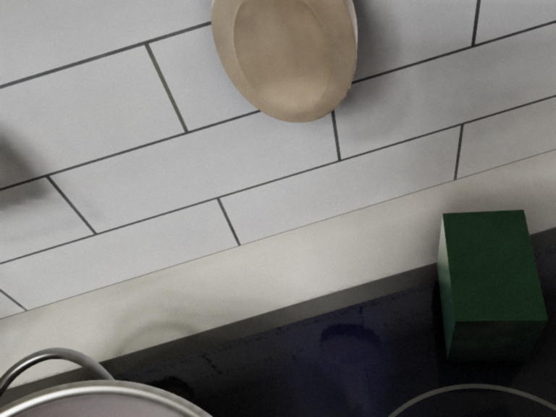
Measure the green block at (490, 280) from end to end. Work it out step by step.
Actual size ≈ 5.1 cm
Edge pixels: (483, 211), (499, 361)
Size in the image = sqrt((499 - 483)^2 + (361 - 211)^2) = 151 px
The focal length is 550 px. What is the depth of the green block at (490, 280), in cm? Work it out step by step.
Distance = focal length * actual size / size in the image = 550 * 5.1 / 151 = 18.6 cm
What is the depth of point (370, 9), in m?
0.162
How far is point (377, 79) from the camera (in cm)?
18.4
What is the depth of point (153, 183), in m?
0.199
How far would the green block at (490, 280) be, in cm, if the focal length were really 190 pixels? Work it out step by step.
Distance = focal length * actual size / size in the image = 190 * 5.1 / 151 = 6.4 cm
